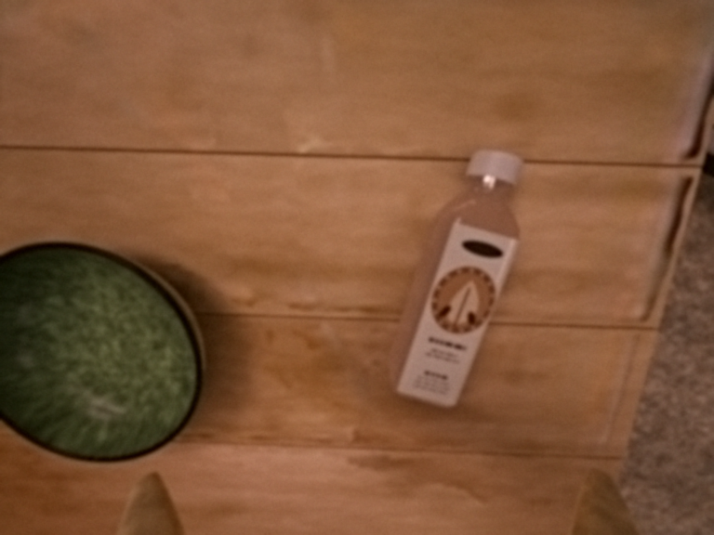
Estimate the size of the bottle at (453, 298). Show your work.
Real size ≈ 18.3 cm
Opposite edges: (419, 401), (494, 177)
Apparent size = sqrt((494 - 419)^2 + (401 - 177)^2) = 236 px
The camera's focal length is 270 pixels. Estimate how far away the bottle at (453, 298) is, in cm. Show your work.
Distance = focal length * real size / apparent size = 270 * 18.3 / 236 = 20.9 cm
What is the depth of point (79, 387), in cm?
27.2
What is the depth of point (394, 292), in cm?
26.3
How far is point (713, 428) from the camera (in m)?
0.802
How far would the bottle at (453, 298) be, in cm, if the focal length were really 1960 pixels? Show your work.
Distance = focal length * real size / apparent size = 1960 * 18.3 / 236 = 152.0 cm
